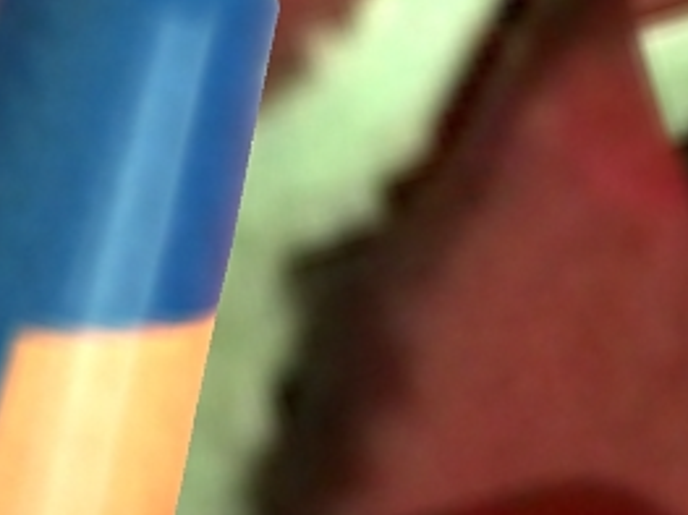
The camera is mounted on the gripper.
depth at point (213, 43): 6.7 cm.
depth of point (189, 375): 7.1 cm.
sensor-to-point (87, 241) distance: 6.5 cm.
